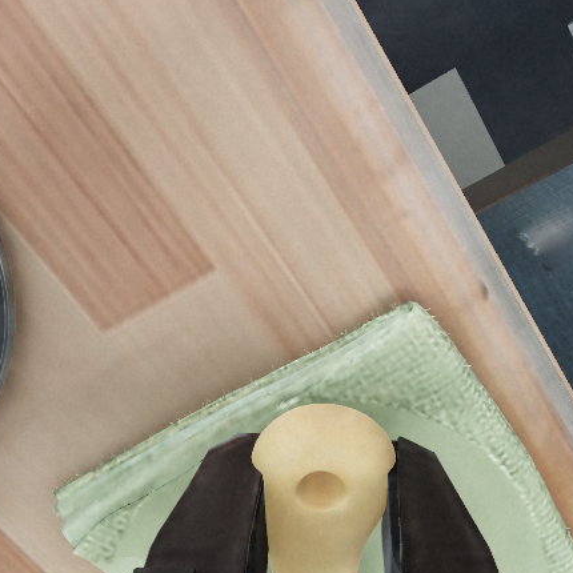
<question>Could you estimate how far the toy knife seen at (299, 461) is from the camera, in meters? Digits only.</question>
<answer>0.125</answer>
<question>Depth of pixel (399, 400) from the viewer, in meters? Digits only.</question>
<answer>0.152</answer>
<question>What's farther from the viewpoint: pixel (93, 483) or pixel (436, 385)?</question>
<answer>pixel (93, 483)</answer>
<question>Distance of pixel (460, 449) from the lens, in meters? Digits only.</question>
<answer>0.158</answer>
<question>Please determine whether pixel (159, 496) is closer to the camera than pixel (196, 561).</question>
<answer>No</answer>
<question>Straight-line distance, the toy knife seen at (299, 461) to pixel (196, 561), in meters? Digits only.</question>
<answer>0.025</answer>
